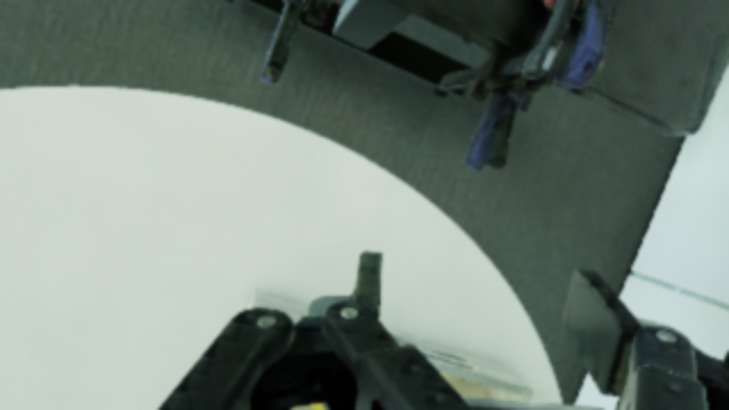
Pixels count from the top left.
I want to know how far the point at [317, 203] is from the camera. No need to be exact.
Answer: About 51cm
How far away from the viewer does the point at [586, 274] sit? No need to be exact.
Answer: About 16cm
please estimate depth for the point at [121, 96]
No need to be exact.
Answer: About 47cm
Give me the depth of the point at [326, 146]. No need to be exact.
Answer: About 51cm
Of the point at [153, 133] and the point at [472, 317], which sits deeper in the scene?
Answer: The point at [472, 317]
